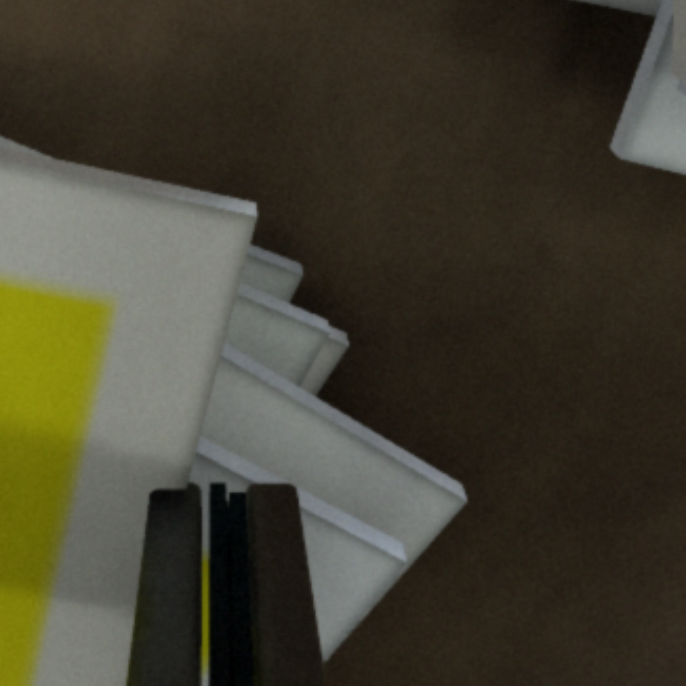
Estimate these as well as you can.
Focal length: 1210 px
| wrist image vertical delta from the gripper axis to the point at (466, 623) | 2.0 inches down. |
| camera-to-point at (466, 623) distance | 8.4 inches. |
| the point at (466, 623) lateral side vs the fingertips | Right. |
